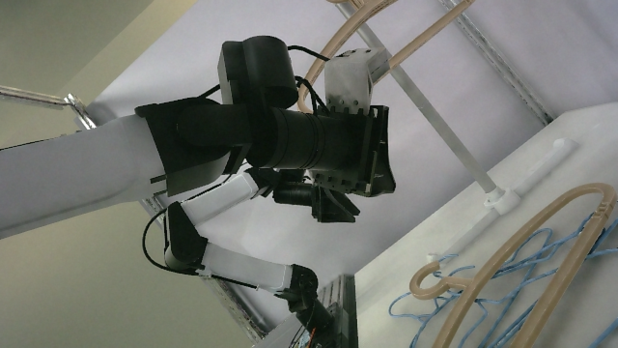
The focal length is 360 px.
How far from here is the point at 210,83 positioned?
3.691ft

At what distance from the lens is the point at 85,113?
115.5cm

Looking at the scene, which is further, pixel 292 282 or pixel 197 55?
pixel 197 55

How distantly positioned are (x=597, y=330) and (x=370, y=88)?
31.2 centimetres

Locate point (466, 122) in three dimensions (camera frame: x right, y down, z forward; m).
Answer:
(0.454, -0.149, 1.045)

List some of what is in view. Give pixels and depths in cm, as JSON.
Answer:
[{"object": "clothes rack", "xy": [495, 209], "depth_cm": 68.6}, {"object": "beige hanger", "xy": [456, 320], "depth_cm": 44.2}]

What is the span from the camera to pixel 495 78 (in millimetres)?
1030

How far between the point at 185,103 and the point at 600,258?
0.471 meters

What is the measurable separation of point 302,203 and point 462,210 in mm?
377

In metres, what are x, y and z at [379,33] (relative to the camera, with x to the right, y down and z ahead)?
(0.207, -0.410, 1.059)

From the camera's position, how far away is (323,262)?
1115 mm

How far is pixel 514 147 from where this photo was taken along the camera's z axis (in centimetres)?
103.4

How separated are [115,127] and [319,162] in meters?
0.178

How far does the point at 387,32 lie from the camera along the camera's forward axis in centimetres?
105.7

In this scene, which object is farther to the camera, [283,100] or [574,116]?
[574,116]

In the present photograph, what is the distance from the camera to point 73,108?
45.76 inches

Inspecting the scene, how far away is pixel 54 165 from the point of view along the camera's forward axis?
25.0 centimetres

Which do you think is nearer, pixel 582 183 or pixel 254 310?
pixel 582 183
